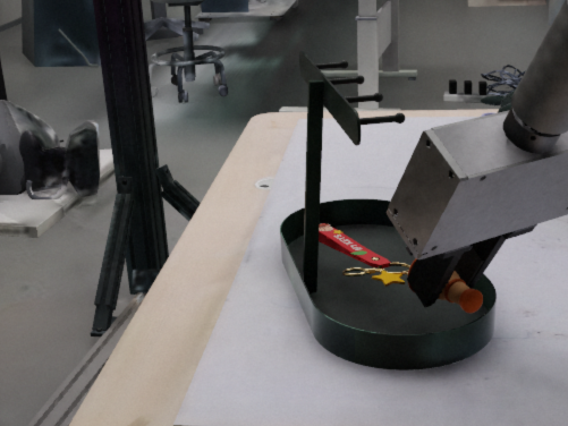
Give me the range from the camera to the cowboy keychain at (356, 252).
The camera sees the cowboy keychain at (356, 252) at a depth of 31.1 inches.
Give me the range from the camera to the spot at pixel (92, 247).
The camera sees the spot at pixel (92, 247) at a depth of 100.2 inches.
Give me the range from the camera to the spot at pixel (140, 128).
The camera sees the spot at pixel (140, 128) at a depth of 81.5 inches.
Give me the range from the camera to the spot at pixel (449, 425).
The camera sees the spot at pixel (449, 425) at a depth of 23.9 inches.
Give me the range from the camera to the spot at pixel (150, 371).
The camera sees the spot at pixel (150, 371) at a depth of 28.9 inches.
Give me the range from the camera to the spot at pixel (550, 103).
The camera sees the spot at pixel (550, 103) at a depth of 20.8 inches.
How far is the spot at pixel (491, 99) from me, looking through this camera?
From the viewpoint of this photo, the spot at pixel (491, 99) is 51.3 inches away.
